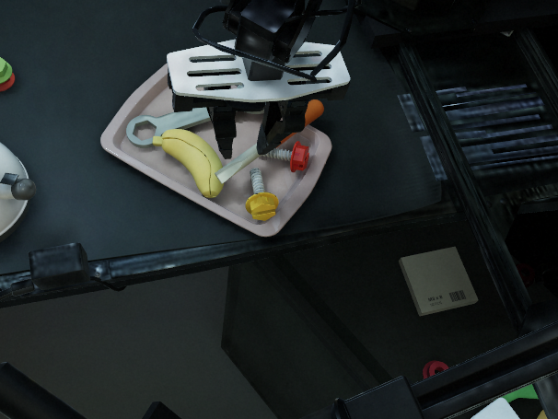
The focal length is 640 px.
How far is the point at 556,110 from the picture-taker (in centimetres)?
77.2

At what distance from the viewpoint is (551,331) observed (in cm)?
29.2

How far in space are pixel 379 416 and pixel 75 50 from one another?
59.8cm

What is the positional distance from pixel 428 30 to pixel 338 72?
28.2 centimetres

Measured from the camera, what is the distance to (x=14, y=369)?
0.377 metres

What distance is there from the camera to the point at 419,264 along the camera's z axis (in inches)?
32.32

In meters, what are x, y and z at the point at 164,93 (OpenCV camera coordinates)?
(-0.131, -0.132, 0.722)

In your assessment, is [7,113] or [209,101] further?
[7,113]

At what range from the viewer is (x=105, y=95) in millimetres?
715

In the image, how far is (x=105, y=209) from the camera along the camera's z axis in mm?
646

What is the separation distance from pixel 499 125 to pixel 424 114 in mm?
95

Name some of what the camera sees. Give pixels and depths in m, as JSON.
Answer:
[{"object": "yellow banana", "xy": [204, 175], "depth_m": 0.641}, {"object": "flat carton", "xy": [441, 288], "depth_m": 0.808}, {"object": "toy screw", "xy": [264, 205], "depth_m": 0.631}]

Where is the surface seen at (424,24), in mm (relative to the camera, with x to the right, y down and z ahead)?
(177, -227, 768)

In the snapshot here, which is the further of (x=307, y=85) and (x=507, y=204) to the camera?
(x=507, y=204)

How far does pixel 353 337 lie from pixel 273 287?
0.141 metres

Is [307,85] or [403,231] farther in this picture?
[403,231]

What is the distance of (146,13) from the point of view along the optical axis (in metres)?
0.782

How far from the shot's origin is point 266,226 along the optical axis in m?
0.641
